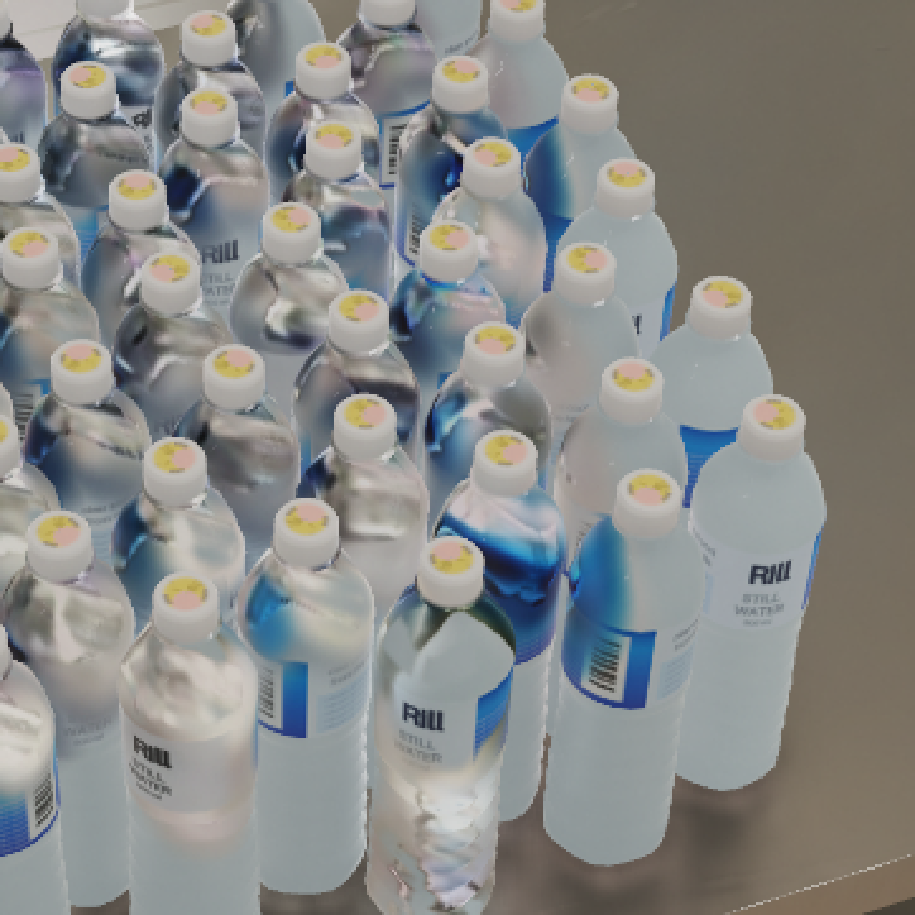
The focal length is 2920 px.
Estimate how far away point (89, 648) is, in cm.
128.4
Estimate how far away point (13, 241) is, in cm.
139.6
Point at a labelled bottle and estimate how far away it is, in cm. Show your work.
Pixel: (635, 628)
Edges: (561, 659), (692, 674)
Size in the image = √((692 − 561)² + (674 − 659)²) = 132 px
Physical size ≈ 6.0 cm
Depth = focal length × physical size / size in the image = 2920 × 6.0 / 132 = 132.7 cm
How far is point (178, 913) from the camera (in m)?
1.361
